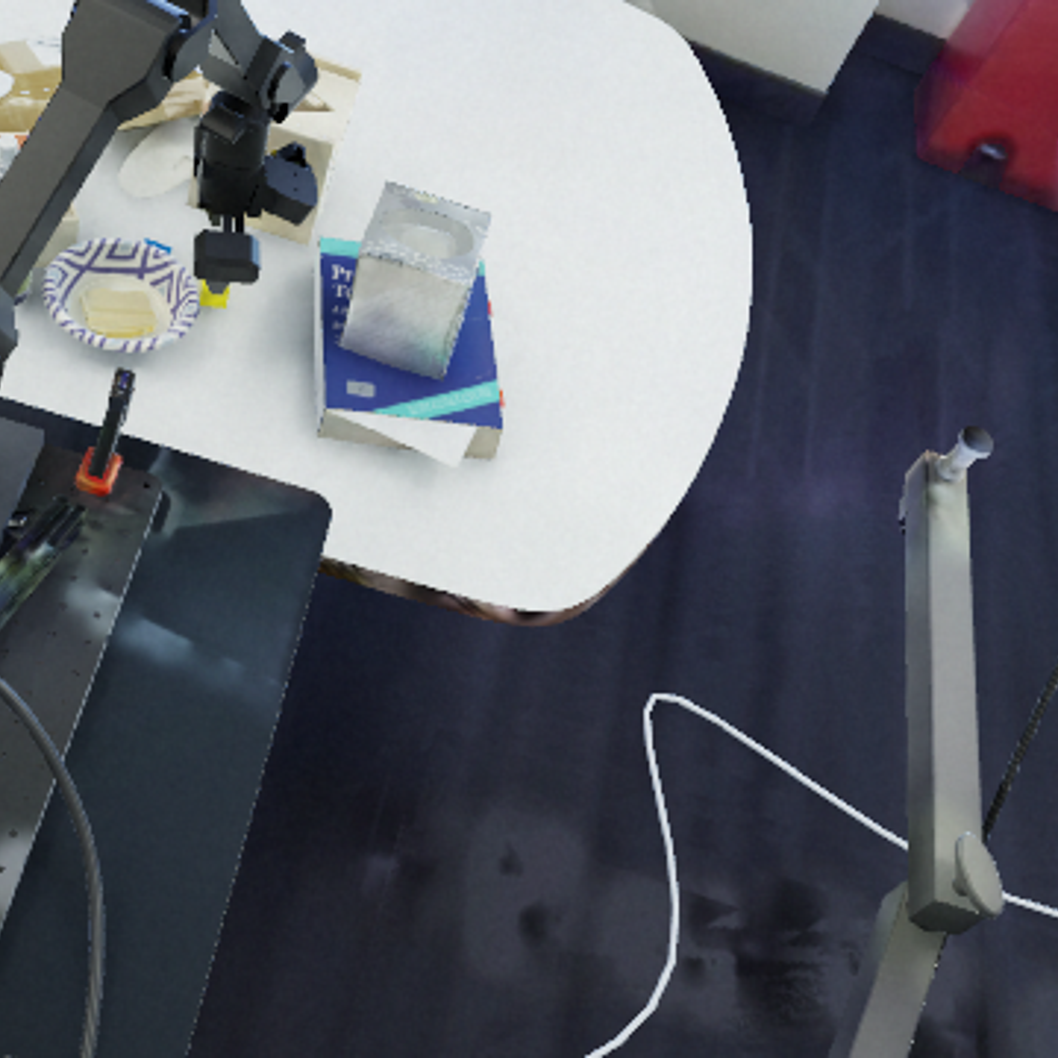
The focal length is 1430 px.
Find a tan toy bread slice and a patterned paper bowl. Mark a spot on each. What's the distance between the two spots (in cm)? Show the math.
Tan toy bread slice: at (113, 315), depth ~ 141.2 cm
Patterned paper bowl: at (151, 277), depth ~ 145.2 cm
Difference in the image plane ~ 5.4 cm
Depth difference = 145.2 - 141.2 = 4.0 cm
Total distance = sqrt(difference in the image plane**2 + depth difference**2) = sqrt(5.4**2 + 4.0**2) = 6.7 cm
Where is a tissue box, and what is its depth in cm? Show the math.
Location: (407, 327)
Edges: (388, 364), (436, 196)
Size in the image = sqrt((436 - 388)**2 + (364 - 196)**2) = 175 px
True size ~ 17.0 cm
Depth = focal length * true size / size in the image = 1430 * 17.0 / 175 = 138.9 cm
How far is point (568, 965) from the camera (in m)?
1.961
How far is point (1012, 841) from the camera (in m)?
2.279
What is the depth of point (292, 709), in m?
2.080
